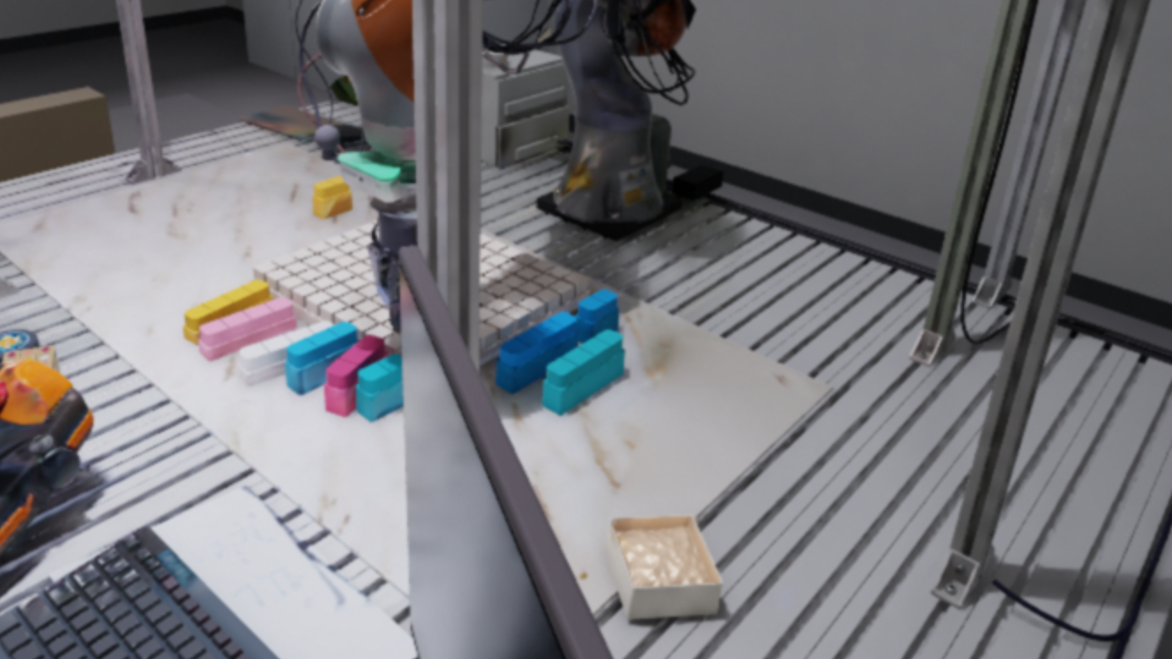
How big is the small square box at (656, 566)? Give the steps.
Actual size: about 9.7 cm
Edges: (611, 569), (713, 563)
Size in pixels = sqrt((713 - 611)^2 + (569 - 563)^2) = 102 px
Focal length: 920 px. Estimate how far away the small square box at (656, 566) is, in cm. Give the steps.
Depth = focal length * actual size / size in pixels = 920 * 9.7 / 102 = 87.5 cm
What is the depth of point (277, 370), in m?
1.17
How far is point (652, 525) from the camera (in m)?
0.91
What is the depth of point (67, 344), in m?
1.23
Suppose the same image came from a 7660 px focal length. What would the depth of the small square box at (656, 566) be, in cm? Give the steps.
Depth = focal length * actual size / size in pixels = 7660 * 9.7 / 102 = 728.5 cm
